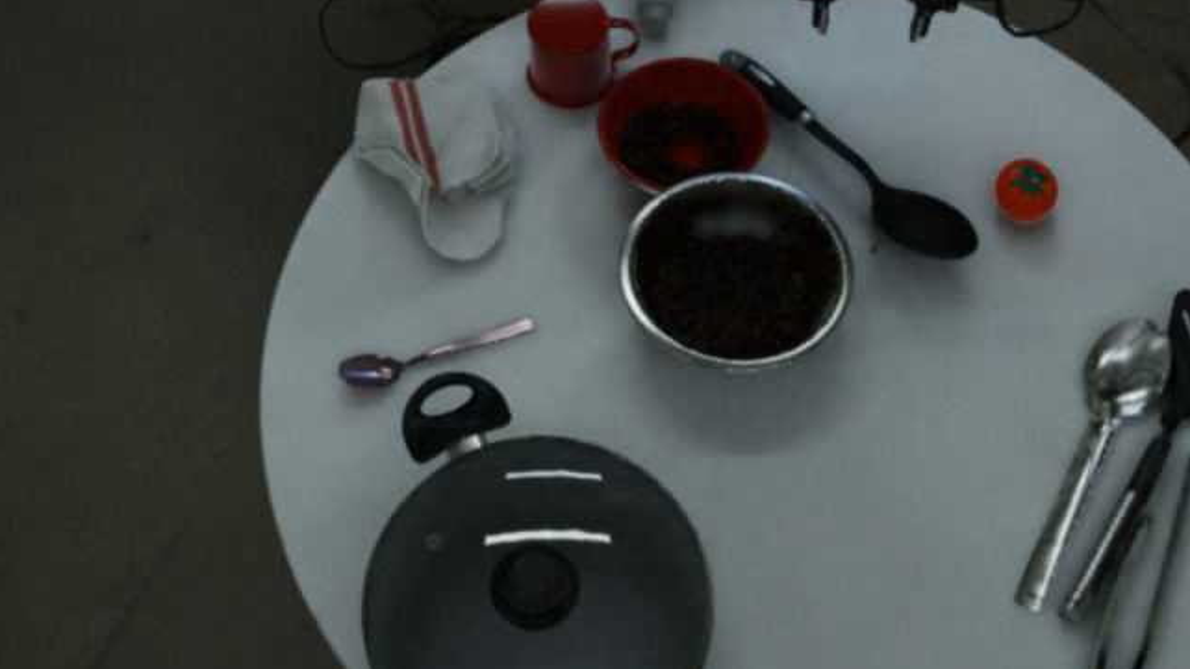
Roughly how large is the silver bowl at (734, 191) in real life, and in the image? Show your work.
Physical size ≈ 19.9 cm
Edges: (619, 272), (854, 272)
Apparent size = 854 - 619 = 235 px
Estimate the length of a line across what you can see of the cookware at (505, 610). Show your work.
Physical size ≈ 24.2 cm
Edges: (361, 610), (713, 610)
Apparent size = 713 - 361 = 352 px
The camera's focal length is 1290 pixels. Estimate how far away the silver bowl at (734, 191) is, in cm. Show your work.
Distance from the camera = focal length · physical size / apparent size = 1290 · 19.9 / 235 = 109.2 cm
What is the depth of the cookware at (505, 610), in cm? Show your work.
Distance from the camera = focal length · physical size / apparent size = 1290 · 24.2 / 352 = 88.7 cm
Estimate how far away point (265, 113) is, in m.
2.197
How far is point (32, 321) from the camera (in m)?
1.966
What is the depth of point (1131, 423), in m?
1.105
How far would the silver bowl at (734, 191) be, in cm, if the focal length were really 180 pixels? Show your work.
Distance from the camera = focal length · physical size / apparent size = 180 · 19.9 / 235 = 15.2 cm
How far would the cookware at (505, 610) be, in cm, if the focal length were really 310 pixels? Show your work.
Distance from the camera = focal length · physical size / apparent size = 310 · 24.2 / 352 = 21.3 cm
